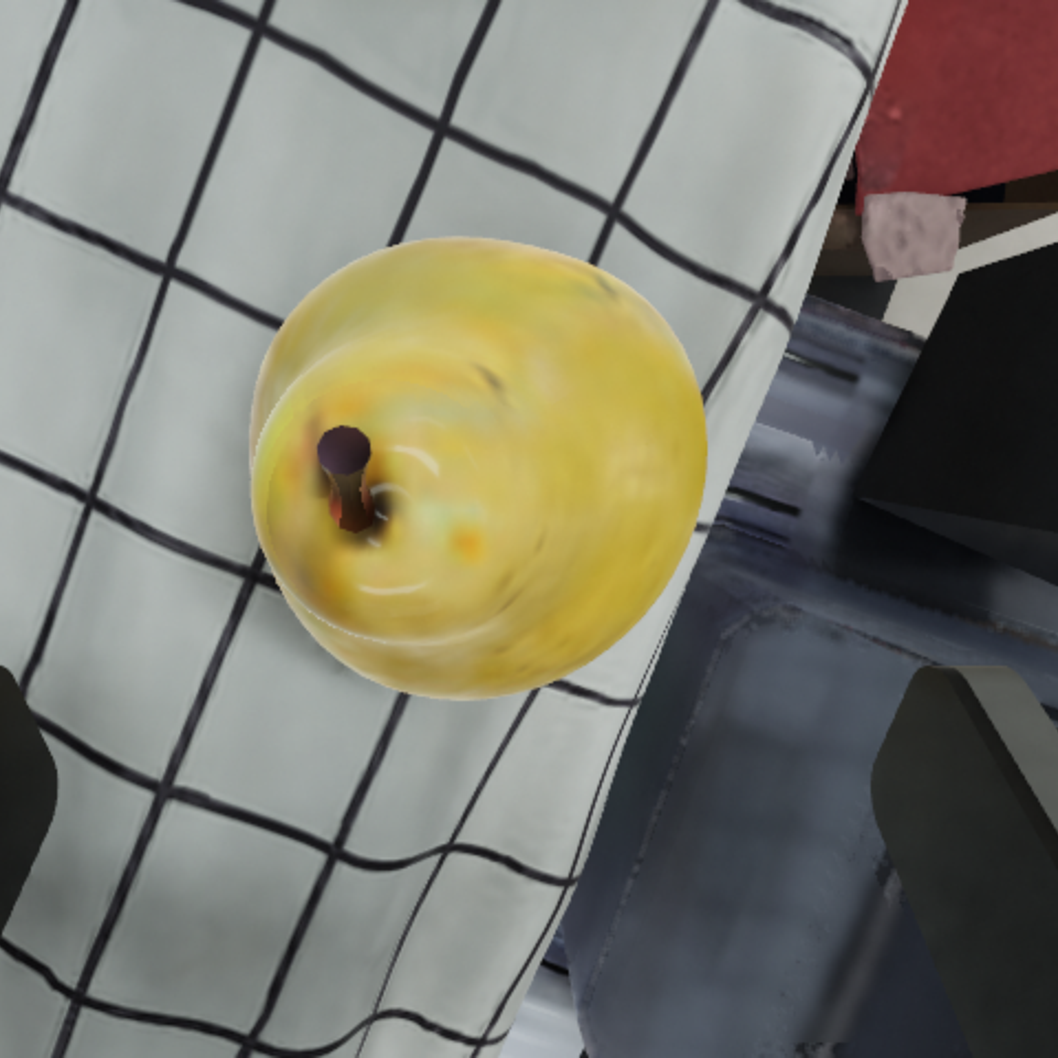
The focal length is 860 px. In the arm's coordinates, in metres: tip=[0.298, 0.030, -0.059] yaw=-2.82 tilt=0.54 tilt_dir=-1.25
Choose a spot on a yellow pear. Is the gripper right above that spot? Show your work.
Yellow pear: pixel (543, 424)
Where the gripper would land: (466, 640)
Error right in the picture ~ 0.009 m
Error up in the picture ~ 0.027 m
Picture right, in the arm's axes = (cos(yaw), sin(yaw)) = (cos(-2.82), sin(-2.82)) = (-0.949, -0.316)
Picture up, in the arm's axes = (-sin(yaw), cos(yaw)) = (0.316, -0.949)
Move = error right * picture right + error up * picture up = 0.009 * (-0.949, -0.316) + 0.027 * (0.316, -0.949) = (0.000, -0.028) m
Target = tip + move = (0.298, 0.030) + (0.000, -0.028) = (0.298, 0.002) m
Length of the move = sqrt(0.000**2 + (-0.028)**2) = 0.028 m
Lined up (within 0.02 m)? 0.028 >= 0.02, so no
